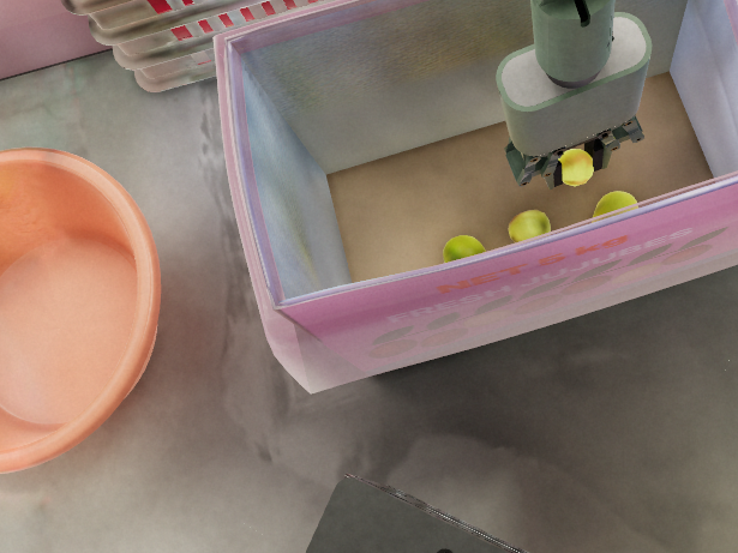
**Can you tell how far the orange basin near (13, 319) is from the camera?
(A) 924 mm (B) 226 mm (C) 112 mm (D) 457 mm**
A

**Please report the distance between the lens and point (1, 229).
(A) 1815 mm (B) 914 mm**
B

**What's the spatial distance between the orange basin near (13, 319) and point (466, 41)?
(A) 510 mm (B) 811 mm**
A

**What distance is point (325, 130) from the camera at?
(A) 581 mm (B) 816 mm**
B

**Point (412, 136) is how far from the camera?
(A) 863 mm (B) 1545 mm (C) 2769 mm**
A

